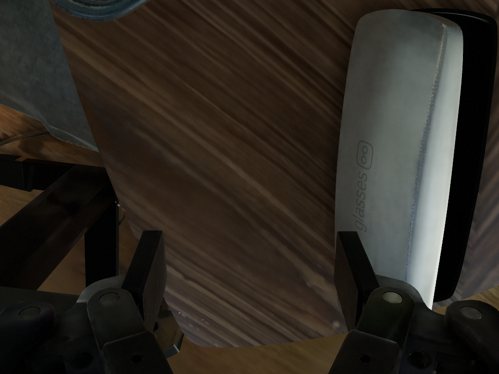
Query: Distance and direction, both horizontal and vertical, from the gripper's aim to the glasses case at (418, 203)?
Result: Approximately 6.6 cm right and 1.0 cm up.
Query: Along the tool's pointing axis, how far past the tip is the glasses case at (418, 203)?
Result: Approx. 1.9 cm.
Query: Compute the lateral displacement of the surface at (365, 174) from the center of the fingertips.
Result: Probably 5.0 cm right.
Query: Please report the up or down distance, in the wrist camera image, between the gripper's pointing line and the surface at (405, 165).
Result: The surface at (405, 165) is 2.4 cm up.
Query: Report the horizontal and vertical correction that brings the gripper in line with the surface at (255, 107).
Result: Shift 0.3 cm right and 2.9 cm up.
Query: Which way to the surface at (405, 165) from the tool tip, left or right?
Result: The surface at (405, 165)? right.
